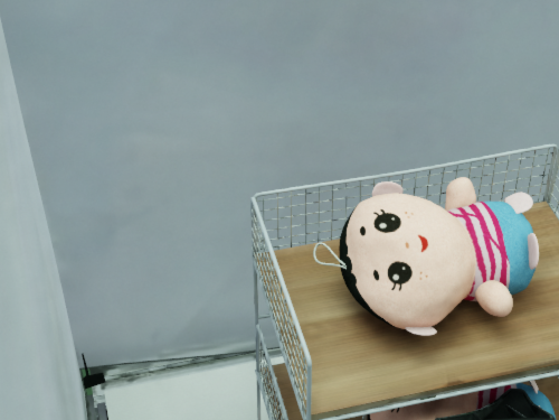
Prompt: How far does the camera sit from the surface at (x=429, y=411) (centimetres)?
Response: 95.2

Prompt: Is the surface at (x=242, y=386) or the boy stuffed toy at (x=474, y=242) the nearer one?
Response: boy stuffed toy at (x=474, y=242)

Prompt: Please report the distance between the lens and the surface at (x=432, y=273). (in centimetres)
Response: 86.7

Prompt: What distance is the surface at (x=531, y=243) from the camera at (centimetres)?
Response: 90.0

